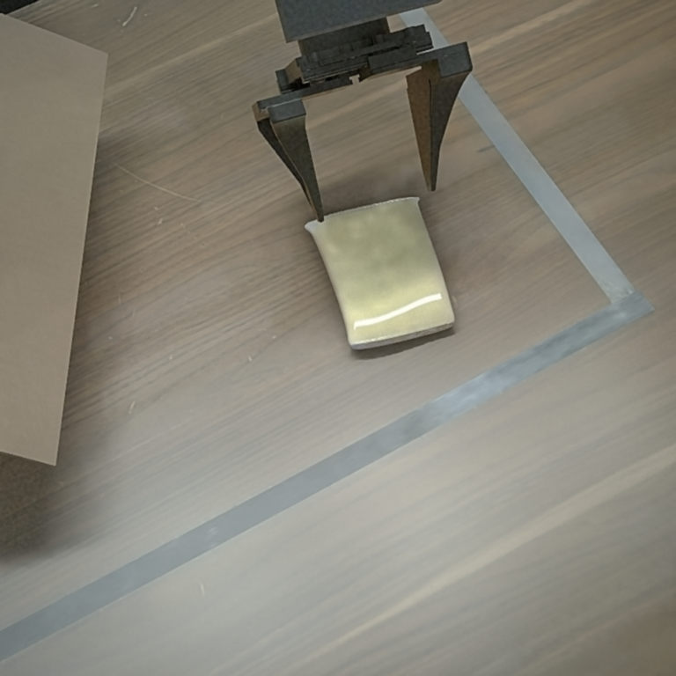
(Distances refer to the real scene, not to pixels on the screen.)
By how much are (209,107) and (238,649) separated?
40.7 centimetres

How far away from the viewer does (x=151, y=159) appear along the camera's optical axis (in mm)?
950

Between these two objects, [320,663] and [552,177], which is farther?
[552,177]

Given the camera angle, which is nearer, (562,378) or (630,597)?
(630,597)

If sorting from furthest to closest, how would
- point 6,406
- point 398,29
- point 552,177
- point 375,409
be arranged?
point 398,29 → point 552,177 → point 375,409 → point 6,406

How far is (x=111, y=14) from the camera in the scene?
1.02 metres

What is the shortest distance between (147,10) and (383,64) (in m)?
0.32

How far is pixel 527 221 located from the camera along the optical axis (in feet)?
2.98

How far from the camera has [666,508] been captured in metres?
0.80

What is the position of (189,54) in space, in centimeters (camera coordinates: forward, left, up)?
(99.6, 11.3, 21.6)

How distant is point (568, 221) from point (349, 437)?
8.68 inches

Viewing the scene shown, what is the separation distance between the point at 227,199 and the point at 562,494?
316 millimetres

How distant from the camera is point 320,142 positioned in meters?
0.95

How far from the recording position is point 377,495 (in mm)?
816

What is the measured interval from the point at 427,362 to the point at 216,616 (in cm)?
21.4

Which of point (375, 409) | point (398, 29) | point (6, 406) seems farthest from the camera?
point (398, 29)

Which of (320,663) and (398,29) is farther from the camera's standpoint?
(398,29)

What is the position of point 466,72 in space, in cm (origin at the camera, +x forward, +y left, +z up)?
(77.7, -7.6, 15.7)

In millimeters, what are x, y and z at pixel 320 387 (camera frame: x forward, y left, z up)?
(854, 11, -32)

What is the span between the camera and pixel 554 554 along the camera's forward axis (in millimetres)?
792

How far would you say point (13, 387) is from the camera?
76.0 centimetres

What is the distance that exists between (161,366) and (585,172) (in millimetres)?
327

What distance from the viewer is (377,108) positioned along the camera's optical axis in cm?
96.2
